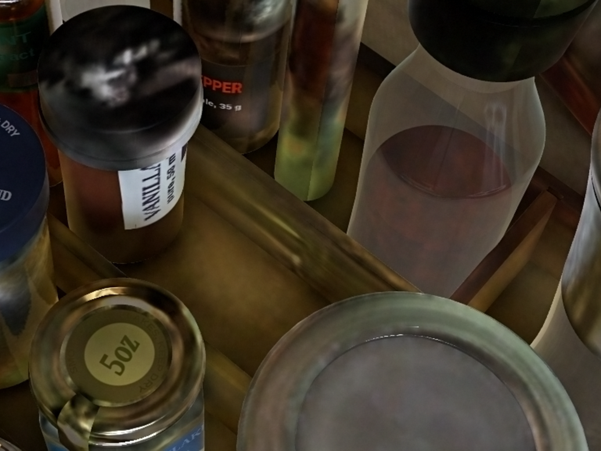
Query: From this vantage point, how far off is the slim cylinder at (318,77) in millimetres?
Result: around 404 mm
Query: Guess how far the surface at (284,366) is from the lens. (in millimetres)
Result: around 229 mm
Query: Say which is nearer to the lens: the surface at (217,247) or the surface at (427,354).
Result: the surface at (427,354)
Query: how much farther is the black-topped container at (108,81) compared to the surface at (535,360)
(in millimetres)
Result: around 146 mm
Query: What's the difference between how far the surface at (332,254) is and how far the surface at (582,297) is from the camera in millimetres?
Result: around 131 mm
